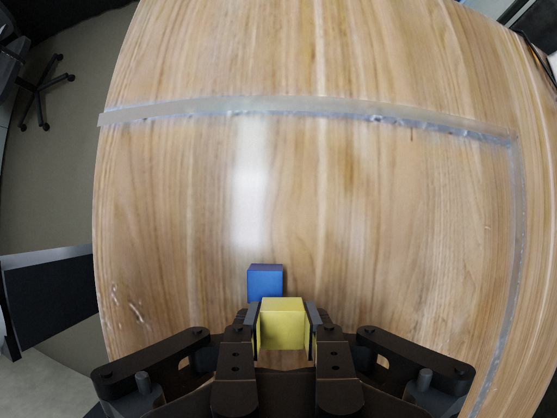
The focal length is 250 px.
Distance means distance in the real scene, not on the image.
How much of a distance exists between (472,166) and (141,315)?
35.3cm

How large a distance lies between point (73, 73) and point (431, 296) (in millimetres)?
2056

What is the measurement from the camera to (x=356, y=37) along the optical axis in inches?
7.79

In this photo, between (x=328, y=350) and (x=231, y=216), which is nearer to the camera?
(x=328, y=350)

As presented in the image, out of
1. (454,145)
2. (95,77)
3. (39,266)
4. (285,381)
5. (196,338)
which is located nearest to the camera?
(285,381)

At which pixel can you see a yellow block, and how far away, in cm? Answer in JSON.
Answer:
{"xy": [290, 333], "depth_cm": 13.0}

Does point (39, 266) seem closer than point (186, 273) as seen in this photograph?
No

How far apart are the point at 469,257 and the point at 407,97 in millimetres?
167

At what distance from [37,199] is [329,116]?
1.860 metres

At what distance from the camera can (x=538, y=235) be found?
0.625ft

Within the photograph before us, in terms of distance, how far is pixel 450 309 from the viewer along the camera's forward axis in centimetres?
19.1

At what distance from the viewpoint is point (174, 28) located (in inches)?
7.90

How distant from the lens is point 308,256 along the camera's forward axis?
0.637ft

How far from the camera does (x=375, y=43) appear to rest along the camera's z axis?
0.648 feet

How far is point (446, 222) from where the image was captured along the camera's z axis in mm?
193

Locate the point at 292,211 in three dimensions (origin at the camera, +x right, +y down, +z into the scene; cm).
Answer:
(1.1, 0.2, 19.5)

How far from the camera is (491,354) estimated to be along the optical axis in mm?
188

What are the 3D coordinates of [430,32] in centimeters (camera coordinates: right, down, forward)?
(17.6, -20.4, 19.8)
